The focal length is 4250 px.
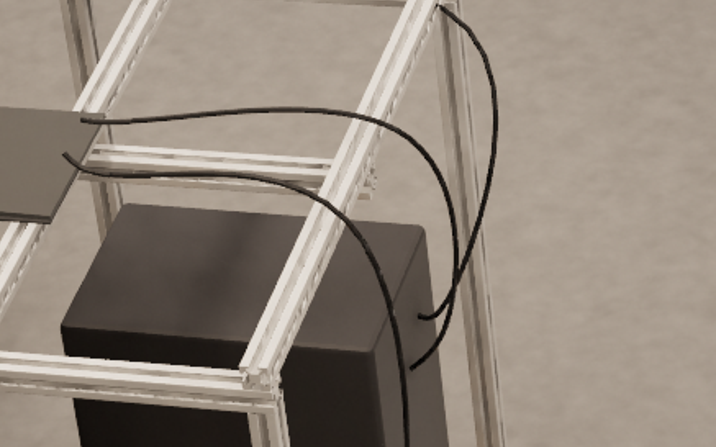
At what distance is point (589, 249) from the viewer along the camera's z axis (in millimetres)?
4019

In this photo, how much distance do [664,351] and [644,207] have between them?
0.725 ft

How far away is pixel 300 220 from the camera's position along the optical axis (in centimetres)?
330.2

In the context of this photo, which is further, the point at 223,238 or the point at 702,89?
the point at 702,89

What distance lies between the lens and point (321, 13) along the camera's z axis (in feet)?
14.37

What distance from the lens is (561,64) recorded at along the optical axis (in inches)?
167.93

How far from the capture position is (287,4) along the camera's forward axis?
4401 mm

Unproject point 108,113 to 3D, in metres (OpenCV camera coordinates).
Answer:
(-0.182, -0.080, 3.101)

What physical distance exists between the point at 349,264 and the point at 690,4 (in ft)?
3.81

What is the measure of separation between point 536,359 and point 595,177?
0.918 ft

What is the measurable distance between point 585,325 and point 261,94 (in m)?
0.52

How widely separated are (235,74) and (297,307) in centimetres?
145.7

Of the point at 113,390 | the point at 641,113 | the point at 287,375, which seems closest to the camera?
the point at 113,390

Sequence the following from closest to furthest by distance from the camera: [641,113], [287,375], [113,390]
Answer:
[113,390] < [287,375] < [641,113]

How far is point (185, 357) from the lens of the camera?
10.545 ft

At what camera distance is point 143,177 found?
2.97 m

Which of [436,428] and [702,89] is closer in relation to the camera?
[436,428]

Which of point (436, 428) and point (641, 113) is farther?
point (641, 113)

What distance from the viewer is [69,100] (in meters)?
4.30

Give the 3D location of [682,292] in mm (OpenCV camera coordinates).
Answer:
(301, 64, 3953)

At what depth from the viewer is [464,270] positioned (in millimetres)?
3353

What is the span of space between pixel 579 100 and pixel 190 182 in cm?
121.2

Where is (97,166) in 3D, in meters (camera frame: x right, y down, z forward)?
(-0.188, -0.041, 3.068)
